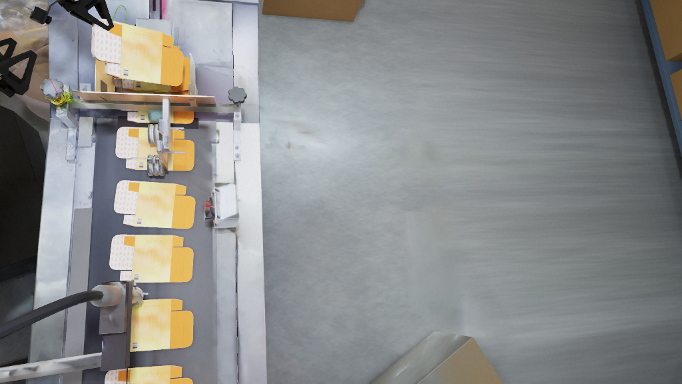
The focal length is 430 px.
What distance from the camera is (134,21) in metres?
1.182

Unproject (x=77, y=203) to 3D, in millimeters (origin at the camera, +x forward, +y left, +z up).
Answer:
(1097, 674, -28)

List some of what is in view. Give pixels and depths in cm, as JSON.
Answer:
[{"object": "silver metal box", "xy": [218, 198], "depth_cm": 107.9}, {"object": "orange carton blank", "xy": [137, 257], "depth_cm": 109.6}]

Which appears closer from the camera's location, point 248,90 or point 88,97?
point 88,97

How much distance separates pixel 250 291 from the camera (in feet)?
3.753

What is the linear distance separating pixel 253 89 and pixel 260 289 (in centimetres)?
57.7

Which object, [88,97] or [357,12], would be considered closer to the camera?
[88,97]

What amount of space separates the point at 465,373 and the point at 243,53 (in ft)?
4.564

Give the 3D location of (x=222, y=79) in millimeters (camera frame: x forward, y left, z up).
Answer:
(1239, 342, 324)

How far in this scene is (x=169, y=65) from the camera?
41.62 inches

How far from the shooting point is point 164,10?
120.0 cm

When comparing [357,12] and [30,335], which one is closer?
[30,335]

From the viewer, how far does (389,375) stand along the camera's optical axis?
182.2 centimetres

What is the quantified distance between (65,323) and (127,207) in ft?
1.004

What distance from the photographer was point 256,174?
122.3 centimetres

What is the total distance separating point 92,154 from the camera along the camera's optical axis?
113.3 cm

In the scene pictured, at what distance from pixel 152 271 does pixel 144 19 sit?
671mm

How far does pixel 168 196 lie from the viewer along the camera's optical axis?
3.771 ft
